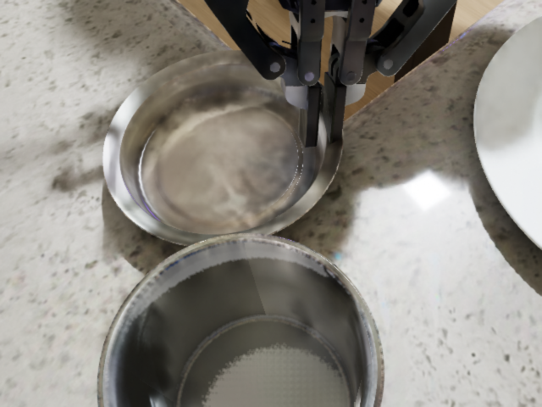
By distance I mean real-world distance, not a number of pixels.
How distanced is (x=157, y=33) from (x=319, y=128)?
0.508 feet

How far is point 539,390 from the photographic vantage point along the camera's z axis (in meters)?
0.264

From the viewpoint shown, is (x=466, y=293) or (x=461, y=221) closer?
(x=466, y=293)

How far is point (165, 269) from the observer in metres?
0.228

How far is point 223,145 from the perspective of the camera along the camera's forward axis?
13.83 inches

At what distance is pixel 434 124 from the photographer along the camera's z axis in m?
0.346

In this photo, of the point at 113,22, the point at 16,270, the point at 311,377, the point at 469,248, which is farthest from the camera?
the point at 113,22

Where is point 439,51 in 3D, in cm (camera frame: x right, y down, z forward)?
(11.4, -10.3, 37.9)

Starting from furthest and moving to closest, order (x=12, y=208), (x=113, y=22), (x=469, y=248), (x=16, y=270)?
(x=113, y=22) > (x=12, y=208) > (x=16, y=270) > (x=469, y=248)

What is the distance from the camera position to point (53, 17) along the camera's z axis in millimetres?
433

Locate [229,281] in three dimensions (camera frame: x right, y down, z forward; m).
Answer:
(-0.019, 0.036, 0.256)

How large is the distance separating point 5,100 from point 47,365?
7.79 inches

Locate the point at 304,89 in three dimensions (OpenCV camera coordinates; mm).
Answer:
(18, -61, 300)

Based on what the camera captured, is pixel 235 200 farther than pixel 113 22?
No

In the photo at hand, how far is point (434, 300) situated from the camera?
29.1 centimetres

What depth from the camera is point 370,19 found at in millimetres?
272

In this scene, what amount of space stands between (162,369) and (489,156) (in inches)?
8.05

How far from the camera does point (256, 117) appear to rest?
36.0cm

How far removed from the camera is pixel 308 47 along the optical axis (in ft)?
0.921

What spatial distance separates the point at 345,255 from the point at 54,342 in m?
0.164

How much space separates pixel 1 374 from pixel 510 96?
0.323m

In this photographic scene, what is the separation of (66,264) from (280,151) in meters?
0.142
